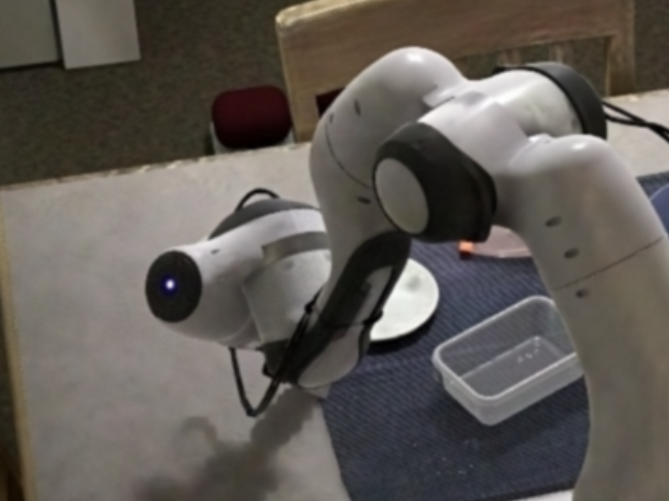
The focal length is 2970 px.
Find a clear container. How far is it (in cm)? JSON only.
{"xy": [503, 370], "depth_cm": 310.8}
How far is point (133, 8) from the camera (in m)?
4.693
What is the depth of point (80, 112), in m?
4.668
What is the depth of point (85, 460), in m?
3.029
